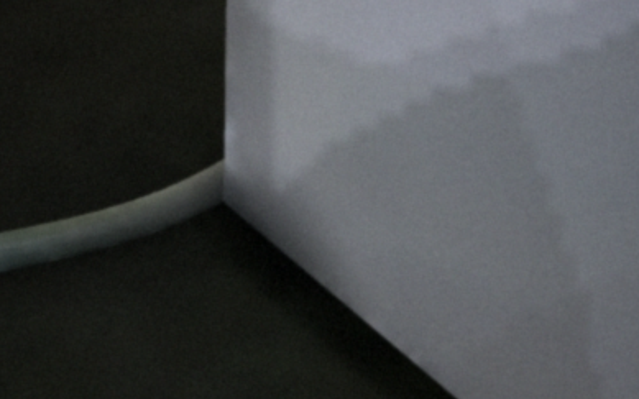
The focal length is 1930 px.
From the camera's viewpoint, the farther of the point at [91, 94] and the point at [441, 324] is the point at [91, 94].
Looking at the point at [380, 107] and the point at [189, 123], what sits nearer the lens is the point at [380, 107].
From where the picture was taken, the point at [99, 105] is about 0.541 m away.
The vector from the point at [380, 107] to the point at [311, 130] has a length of 0.030 m.
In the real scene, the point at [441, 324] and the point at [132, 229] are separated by 0.108 m, point to point.
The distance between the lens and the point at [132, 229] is 0.506 m.
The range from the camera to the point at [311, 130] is 0.430 m.
